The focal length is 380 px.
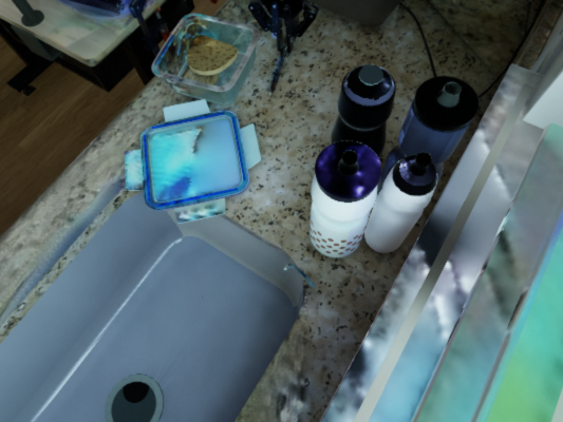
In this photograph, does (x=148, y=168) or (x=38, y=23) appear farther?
(x=38, y=23)

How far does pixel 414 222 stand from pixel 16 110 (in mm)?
2171

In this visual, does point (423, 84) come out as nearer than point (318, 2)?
Yes

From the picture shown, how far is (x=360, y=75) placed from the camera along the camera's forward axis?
1.514 feet

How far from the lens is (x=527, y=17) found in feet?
2.46

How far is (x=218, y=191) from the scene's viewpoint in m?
0.64

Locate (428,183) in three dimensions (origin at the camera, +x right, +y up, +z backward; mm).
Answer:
(157, 30, -404)

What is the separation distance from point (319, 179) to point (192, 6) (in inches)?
58.11

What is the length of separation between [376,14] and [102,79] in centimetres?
105.4

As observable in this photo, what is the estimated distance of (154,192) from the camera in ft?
2.16

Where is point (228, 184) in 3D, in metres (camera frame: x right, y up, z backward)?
(-0.090, 0.047, -0.655)

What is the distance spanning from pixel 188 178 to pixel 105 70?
1033 mm

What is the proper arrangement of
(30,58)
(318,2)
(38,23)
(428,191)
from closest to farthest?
1. (428,191)
2. (318,2)
3. (38,23)
4. (30,58)

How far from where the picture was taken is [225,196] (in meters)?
0.64

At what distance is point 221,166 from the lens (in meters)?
0.67

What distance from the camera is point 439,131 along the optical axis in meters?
0.42

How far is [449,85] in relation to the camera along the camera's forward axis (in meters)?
0.40
